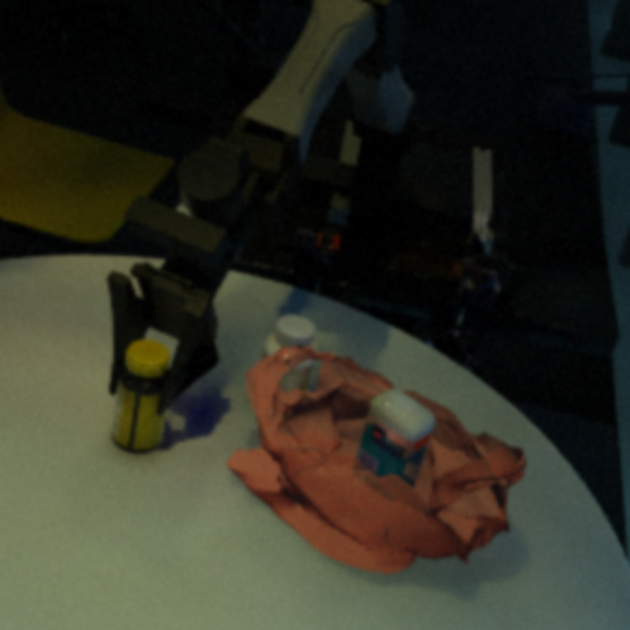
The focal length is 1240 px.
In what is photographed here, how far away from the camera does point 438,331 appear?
157.5 cm

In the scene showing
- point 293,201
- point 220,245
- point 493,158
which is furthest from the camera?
point 493,158

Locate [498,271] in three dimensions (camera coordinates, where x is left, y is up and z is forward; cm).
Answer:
(-24.2, 5.6, 164.7)

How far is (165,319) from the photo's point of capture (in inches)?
46.11

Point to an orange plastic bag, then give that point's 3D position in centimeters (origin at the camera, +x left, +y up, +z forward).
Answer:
(305, 426), at (0.9, -10.8, 119.7)

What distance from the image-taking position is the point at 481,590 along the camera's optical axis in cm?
112.6

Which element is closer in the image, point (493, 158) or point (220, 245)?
point (220, 245)

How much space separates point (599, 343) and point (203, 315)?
0.668 m

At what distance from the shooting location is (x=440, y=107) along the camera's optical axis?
2101 mm

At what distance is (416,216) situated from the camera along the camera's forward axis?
169.3 cm

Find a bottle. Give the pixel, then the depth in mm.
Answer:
(133, 406), 1151 mm

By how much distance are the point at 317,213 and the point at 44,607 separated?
81.1cm

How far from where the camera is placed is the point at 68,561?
1.055m

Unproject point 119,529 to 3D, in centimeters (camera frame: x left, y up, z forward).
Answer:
(17.6, -19.3, 109.8)

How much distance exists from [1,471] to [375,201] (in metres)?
0.735

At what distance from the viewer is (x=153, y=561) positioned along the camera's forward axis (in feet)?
3.527

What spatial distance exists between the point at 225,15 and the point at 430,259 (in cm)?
54.5

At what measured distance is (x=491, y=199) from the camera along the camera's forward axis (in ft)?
5.786

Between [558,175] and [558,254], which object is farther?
[558,175]
